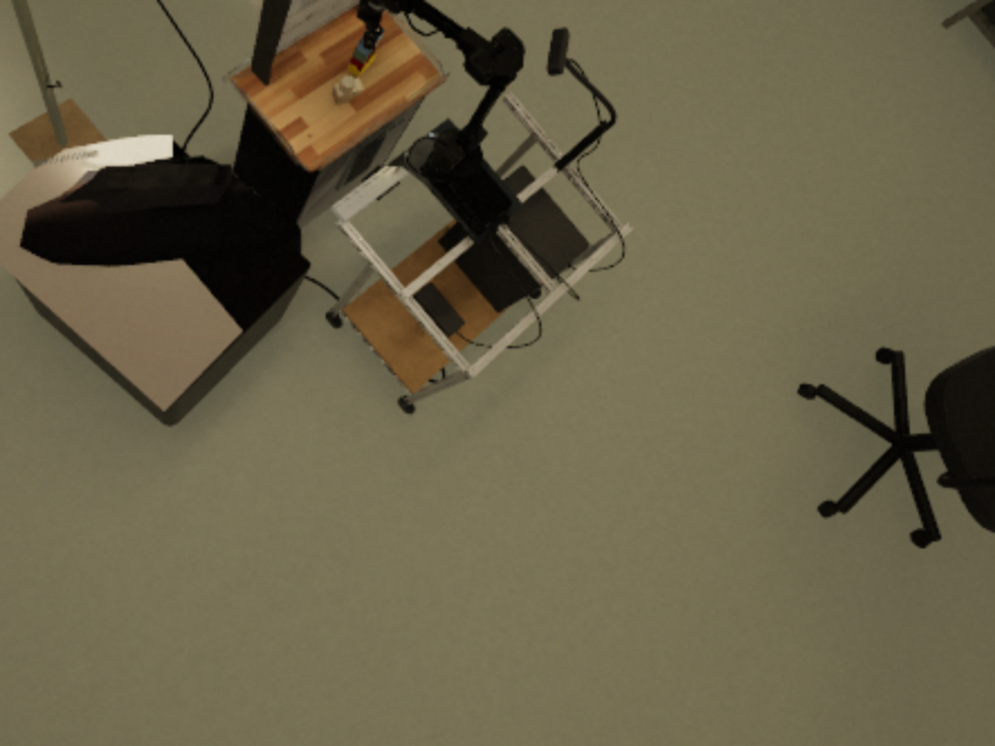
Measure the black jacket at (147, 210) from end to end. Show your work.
Physical size ≈ 45.2 cm
Endpoints: (25, 220), (269, 202)
Apparent size = √((269 - 25)² + (220 - 202)²) = 245 px
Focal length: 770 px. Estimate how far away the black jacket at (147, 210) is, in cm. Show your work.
Distance from the camera = focal length × physical size / apparent size = 770 × 45.2 / 245 = 142.1 cm
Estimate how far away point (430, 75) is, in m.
1.72
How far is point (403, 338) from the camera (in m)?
1.95
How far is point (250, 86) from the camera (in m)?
1.59
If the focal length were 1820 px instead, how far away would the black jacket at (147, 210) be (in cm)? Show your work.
Distance from the camera = focal length × physical size / apparent size = 1820 × 45.2 / 245 = 335.8 cm
